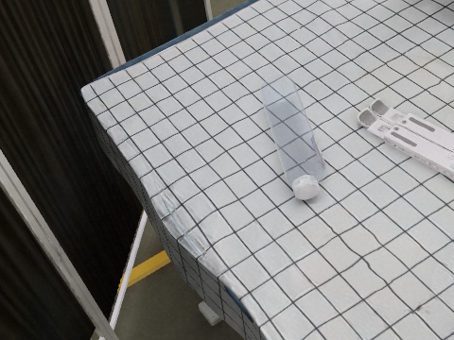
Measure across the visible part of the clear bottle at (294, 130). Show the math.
Real size ≈ 6.0 cm
Edges: (273, 137), (310, 125)
Size in pixels = sqrt((310 - 273)^2 + (137 - 125)^2) = 39 px
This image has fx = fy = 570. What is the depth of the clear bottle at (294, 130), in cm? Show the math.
Distance = focal length * real size / size in pixels = 570 * 6.0 / 39 = 87.7 cm
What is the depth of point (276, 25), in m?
1.155
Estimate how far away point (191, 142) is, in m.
0.983
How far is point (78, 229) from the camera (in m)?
1.278
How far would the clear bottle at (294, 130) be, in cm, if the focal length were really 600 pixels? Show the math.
Distance = focal length * real size / size in pixels = 600 * 6.0 / 39 = 92.3 cm
